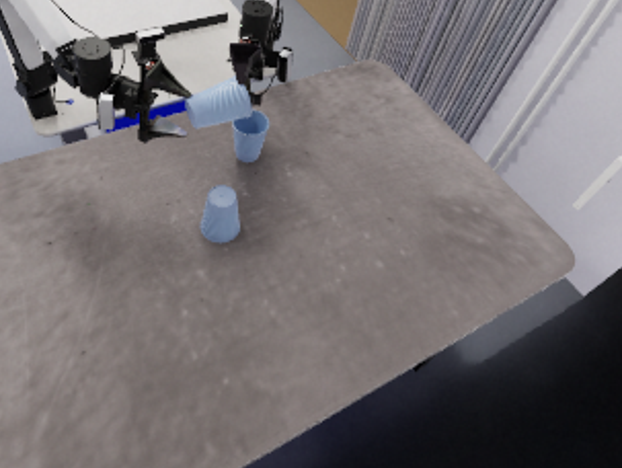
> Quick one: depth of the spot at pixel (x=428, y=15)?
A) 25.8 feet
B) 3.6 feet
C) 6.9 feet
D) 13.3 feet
C
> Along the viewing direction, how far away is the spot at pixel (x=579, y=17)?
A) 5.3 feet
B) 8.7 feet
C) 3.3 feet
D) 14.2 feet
A
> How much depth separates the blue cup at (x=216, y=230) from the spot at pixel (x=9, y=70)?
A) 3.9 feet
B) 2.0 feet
A
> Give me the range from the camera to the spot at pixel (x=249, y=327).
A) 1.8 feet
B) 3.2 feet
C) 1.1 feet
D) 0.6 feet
B
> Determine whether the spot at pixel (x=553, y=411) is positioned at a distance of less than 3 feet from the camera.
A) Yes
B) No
B
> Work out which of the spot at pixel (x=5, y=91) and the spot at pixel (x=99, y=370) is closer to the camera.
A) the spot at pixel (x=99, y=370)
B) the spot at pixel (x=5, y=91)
A
